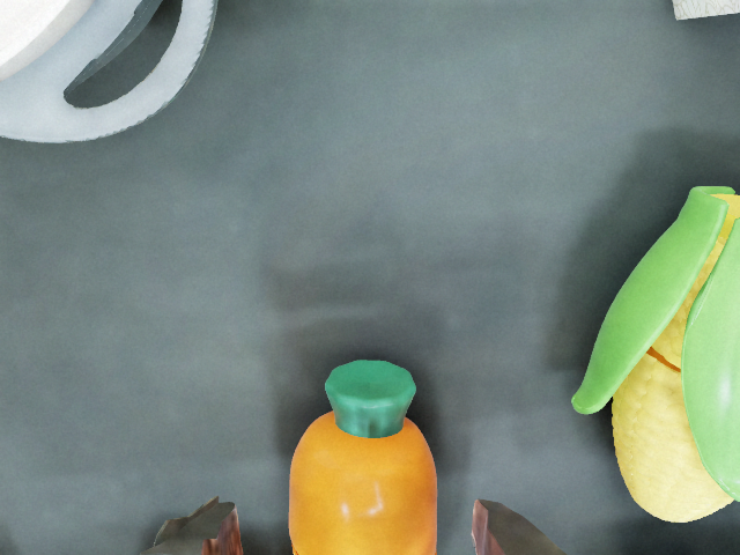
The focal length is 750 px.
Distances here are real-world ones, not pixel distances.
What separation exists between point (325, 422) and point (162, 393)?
0.151 feet

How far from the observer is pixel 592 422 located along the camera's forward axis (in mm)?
195

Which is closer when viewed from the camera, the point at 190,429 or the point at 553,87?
the point at 553,87

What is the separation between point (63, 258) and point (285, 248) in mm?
54

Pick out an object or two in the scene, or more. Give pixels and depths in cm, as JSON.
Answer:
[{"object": "toy corn", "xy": [675, 257], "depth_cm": 15.4}]

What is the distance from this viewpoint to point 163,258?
18.2 centimetres

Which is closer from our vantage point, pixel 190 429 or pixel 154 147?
pixel 154 147

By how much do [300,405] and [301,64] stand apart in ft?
0.277

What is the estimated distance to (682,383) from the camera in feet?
0.496

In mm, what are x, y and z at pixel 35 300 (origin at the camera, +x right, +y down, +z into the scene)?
(-82, 6, 185)

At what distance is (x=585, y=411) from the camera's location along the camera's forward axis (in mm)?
171

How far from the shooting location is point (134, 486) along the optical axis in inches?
7.85

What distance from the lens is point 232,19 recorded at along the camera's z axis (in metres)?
0.166

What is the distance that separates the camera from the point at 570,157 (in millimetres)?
176

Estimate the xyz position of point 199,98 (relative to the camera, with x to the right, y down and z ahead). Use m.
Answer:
(-0.039, -0.041, 0.171)

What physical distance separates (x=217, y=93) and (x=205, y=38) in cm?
5.0

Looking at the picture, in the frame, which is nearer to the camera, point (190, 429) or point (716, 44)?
point (716, 44)

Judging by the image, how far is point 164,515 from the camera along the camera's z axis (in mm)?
202
